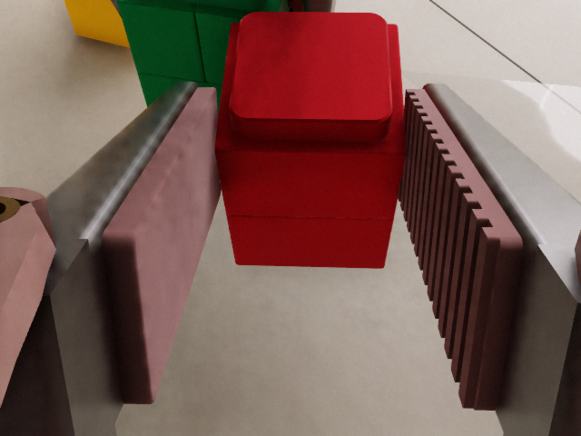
**Question:** From the camera, how far is the red cube at 339,185?
**Answer:** ~11.4 centimeters

**Question:** So how far away from us is pixel 192,381 in this picture?
**Answer:** ~16.0 centimeters

**Question:** Could you estimate how far pixel 551,235 is from the camera?
**Answer:** ~5.6 centimeters

**Question:** What's the z-distance of pixel 270,188 from the camera?
**Answer:** ~11.5 centimeters

**Question:** Tell me the distance from the viewpoint to pixel 48,166.
**Answer:** ~19.5 centimeters

**Question:** Checking: how far is pixel 398,74 from my camera right now?
**Answer:** ~11.6 centimeters

**Question:** the depth at pixel 241,155?
**Answer:** ~10.8 centimeters

